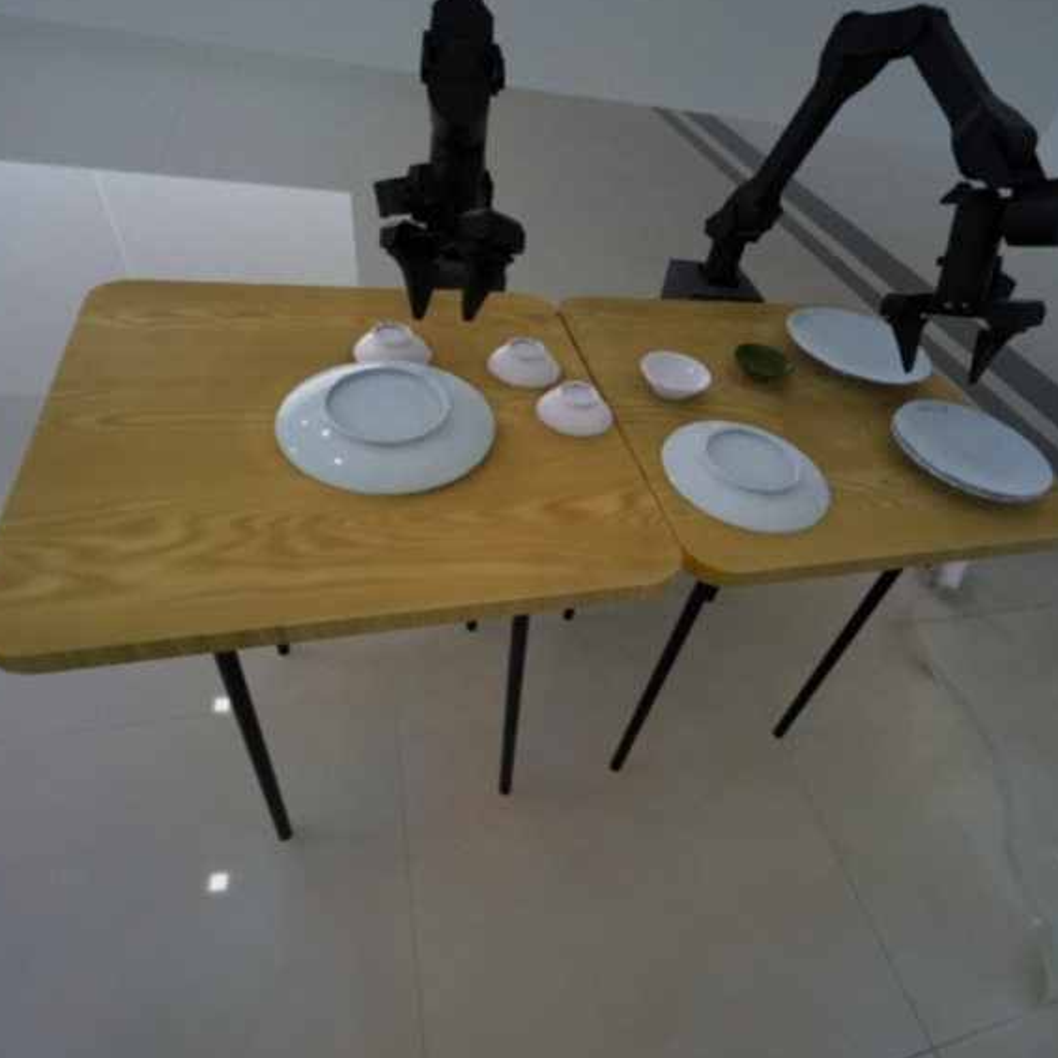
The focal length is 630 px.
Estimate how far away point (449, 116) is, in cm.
57.3
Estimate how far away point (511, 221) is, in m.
0.633
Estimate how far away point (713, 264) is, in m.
1.107
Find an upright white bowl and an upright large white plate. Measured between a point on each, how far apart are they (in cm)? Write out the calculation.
Upright white bowl: at (657, 369), depth ≈ 85.7 cm
Upright large white plate: at (825, 335), depth ≈ 103.0 cm
Difference across the image ≈ 31.9 cm
Depth difference = 103.0 − 85.7 = 17.3 cm
Distance = √(difference across the image² + depth difference²) = √(31.9² + 17.3²) = 36.3 cm
